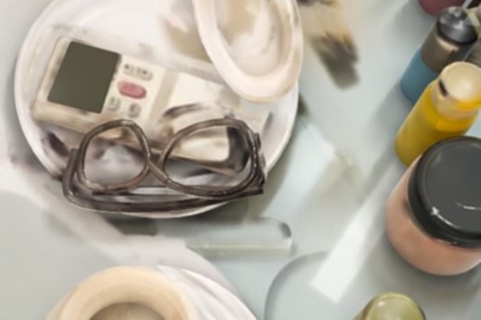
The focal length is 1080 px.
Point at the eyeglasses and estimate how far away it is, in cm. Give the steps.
Position in the image: (234, 192)
Edges: (66, 166), (266, 164)
Size in pixels = √((266 − 66)² + (166 − 164)²) = 200 px
Real size ≈ 12.7 cm
Distance from the camera = focal length × real size / size in pixels = 1080 × 12.7 / 200 = 68.6 cm
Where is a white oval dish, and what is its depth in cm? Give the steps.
Position in the image: (242, 2)
Edges: (199, 32), (295, 0)
Size in pixels = √((295 − 199)² + (32 − 0)²) = 101 px
Real size ≈ 6.6 cm
Distance from the camera = focal length × real size / size in pixels = 1080 × 6.6 / 101 = 70.6 cm
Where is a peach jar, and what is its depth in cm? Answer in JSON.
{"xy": [441, 263], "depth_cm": 67.4}
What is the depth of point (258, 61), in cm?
72.0
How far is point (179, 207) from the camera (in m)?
0.679
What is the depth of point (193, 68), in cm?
74.5
